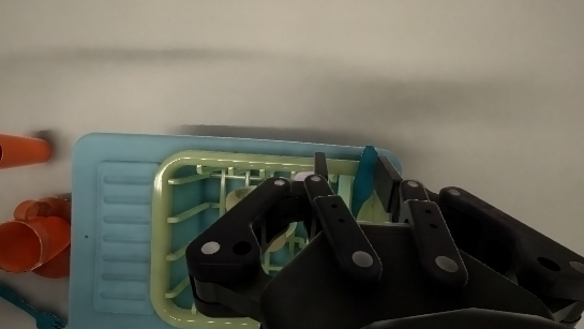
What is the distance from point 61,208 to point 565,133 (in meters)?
0.615

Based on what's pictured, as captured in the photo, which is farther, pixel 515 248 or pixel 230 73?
pixel 230 73

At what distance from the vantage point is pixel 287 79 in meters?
0.293

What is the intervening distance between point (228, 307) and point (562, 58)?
16.66 inches

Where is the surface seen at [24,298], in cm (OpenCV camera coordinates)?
(-33.6, 16.9, 33.3)

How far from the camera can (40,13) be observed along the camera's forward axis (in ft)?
1.017

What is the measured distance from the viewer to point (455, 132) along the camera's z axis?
0.927ft

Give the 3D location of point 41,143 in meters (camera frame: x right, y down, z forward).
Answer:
(-0.295, -0.026, 0.308)

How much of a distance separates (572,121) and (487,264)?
31.8 centimetres

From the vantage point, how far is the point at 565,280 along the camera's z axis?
0.071 meters

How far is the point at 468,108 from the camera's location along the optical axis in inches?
11.01

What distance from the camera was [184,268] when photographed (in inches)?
9.49

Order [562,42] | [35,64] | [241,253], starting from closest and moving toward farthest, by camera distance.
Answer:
[241,253], [562,42], [35,64]

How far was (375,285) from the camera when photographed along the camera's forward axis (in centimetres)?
6.9

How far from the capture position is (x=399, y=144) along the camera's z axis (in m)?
0.288

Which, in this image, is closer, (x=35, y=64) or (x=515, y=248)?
(x=515, y=248)

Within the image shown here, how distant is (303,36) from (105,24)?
23.8cm
